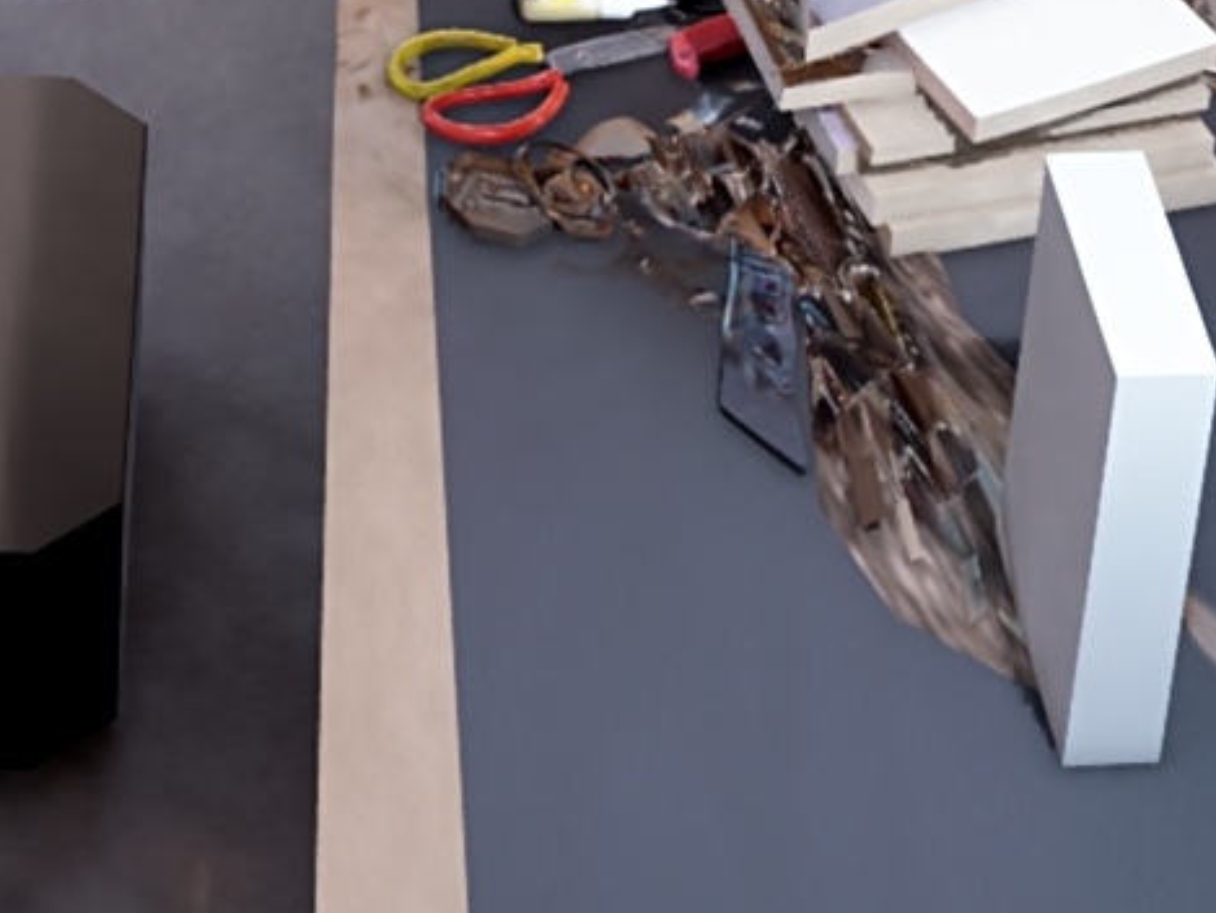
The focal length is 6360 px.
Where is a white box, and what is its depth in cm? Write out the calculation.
Location: (1121, 566)
Endpoints: (1064, 764), (1145, 163)
Size in pixels = √((1145 - 1064)² + (764 - 163)²) = 606 px
Actual size ≈ 36.8 cm
Distance from the camera = focal length × actual size / size in pixels = 6360 × 36.8 / 606 = 386.2 cm
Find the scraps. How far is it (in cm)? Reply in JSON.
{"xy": [898, 512], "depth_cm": 403.9}
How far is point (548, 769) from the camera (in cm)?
381.6
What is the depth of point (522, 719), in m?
3.851
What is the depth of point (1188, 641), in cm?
397.3
